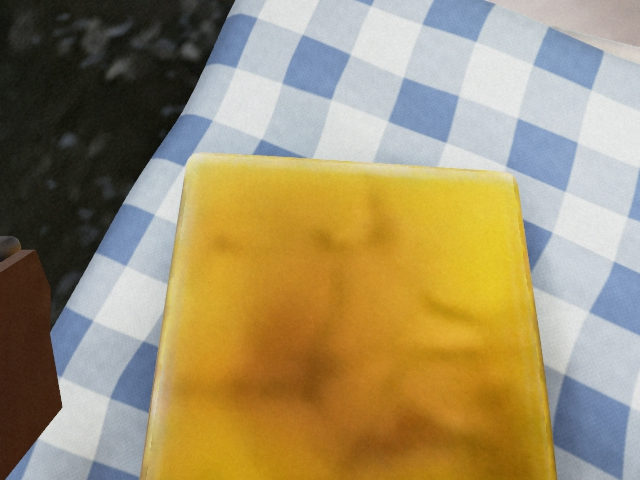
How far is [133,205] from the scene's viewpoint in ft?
0.632

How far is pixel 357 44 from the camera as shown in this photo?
7.68 inches

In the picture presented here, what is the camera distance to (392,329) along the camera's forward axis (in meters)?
0.138

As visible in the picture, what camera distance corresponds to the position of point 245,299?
5.56 inches

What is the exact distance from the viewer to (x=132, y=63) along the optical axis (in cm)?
21.6

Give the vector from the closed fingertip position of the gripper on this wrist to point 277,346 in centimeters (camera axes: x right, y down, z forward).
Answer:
(-1.3, 1.2, 5.1)

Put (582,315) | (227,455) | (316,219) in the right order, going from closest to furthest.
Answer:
1. (227,455)
2. (316,219)
3. (582,315)

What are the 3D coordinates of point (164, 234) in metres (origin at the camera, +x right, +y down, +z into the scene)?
(-0.047, -0.002, 0.188)

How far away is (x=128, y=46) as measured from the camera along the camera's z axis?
218 mm

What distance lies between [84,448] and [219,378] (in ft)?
0.196

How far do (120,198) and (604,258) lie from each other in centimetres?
14.8

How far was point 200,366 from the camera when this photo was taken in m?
0.135

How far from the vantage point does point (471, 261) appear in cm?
14.4

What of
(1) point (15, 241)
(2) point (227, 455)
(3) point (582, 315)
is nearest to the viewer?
(1) point (15, 241)

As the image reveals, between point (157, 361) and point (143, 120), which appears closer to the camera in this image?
point (157, 361)

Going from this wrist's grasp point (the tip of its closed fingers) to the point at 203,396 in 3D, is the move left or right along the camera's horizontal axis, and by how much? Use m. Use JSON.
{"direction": "left", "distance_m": 0.029}

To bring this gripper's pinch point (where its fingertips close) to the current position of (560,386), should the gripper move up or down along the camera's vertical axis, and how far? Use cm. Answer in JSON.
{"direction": "down", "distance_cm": 2.8}

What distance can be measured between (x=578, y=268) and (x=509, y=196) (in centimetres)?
3.6

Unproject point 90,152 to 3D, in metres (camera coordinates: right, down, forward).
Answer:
(-0.077, -0.029, 0.206)

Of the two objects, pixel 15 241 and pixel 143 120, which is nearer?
pixel 15 241

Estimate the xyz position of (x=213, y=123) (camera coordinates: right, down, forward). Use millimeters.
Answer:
(-34, -37, 197)

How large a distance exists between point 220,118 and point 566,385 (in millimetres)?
129

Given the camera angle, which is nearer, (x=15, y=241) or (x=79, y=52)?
(x=15, y=241)

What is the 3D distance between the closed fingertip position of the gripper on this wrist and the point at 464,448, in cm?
5.9

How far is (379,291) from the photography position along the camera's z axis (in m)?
0.141

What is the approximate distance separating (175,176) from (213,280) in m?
0.061

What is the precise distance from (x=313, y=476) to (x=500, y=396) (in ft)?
0.142
